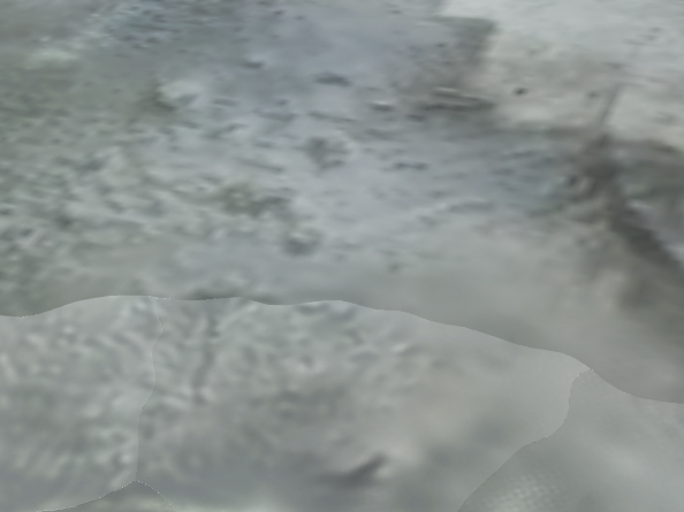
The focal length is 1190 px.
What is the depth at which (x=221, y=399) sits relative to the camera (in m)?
0.267

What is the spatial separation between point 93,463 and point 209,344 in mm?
45

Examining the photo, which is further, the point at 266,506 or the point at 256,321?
the point at 256,321

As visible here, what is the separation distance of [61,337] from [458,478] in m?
0.109

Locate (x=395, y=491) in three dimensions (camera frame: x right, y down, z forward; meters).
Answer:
(0.011, 0.047, 0.240)

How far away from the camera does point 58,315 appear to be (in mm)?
302

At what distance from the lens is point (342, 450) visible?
25.0 centimetres

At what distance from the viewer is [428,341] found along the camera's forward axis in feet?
0.925

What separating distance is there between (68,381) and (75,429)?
19mm

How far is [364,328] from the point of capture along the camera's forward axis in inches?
11.31

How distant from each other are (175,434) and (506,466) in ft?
0.233

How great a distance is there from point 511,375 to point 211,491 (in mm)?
74

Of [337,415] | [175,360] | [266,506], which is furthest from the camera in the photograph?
[175,360]

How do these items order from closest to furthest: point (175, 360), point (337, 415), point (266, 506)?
1. point (266, 506)
2. point (337, 415)
3. point (175, 360)

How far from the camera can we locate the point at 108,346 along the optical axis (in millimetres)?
289

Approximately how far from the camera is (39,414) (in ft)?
0.882

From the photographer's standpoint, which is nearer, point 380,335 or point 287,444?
point 287,444

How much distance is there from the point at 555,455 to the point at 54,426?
11.0cm

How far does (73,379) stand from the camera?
27.9 cm

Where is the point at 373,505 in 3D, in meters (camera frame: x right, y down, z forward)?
(0.006, 0.050, 0.237)

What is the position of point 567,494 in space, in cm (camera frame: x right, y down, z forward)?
(4.5, 4.8, 23.9)

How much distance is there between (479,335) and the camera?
0.283 meters

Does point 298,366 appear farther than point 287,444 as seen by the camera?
Yes
